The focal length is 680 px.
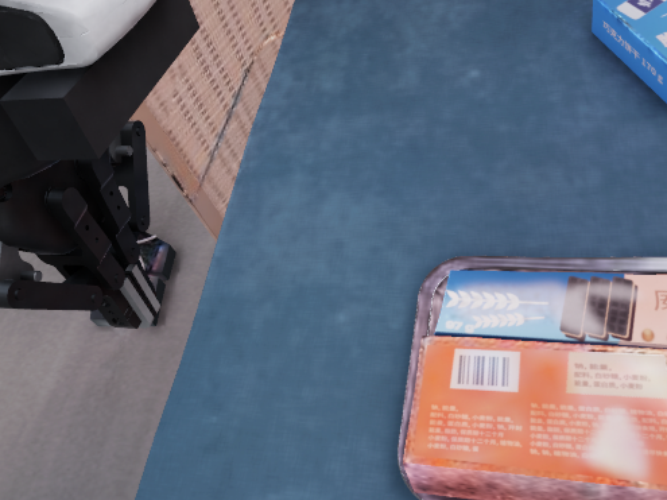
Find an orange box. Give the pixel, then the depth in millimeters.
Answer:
(563,410), 394 millimeters

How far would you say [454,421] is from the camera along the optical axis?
408 millimetres

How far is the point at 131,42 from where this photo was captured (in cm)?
24.8

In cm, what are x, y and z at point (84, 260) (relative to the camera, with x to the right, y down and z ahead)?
(-11.9, 0.5, 33.3)

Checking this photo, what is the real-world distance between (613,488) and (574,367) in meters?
0.072

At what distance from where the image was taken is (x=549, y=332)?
0.432 m

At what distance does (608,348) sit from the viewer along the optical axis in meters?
0.410

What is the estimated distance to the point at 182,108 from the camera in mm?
1026

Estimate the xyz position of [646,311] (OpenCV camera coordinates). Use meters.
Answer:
(0.198, 0.039, 0.421)

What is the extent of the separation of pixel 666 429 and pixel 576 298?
9.8cm

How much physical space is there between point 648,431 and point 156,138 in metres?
0.812

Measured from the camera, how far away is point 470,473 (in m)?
0.392

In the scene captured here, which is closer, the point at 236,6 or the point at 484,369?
the point at 484,369

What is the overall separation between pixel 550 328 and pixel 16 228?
0.313m

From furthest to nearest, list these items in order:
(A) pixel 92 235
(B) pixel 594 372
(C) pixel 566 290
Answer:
(C) pixel 566 290, (B) pixel 594 372, (A) pixel 92 235

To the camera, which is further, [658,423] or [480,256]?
[480,256]

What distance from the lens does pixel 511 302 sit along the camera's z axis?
451 mm

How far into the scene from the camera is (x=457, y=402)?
1.362 ft
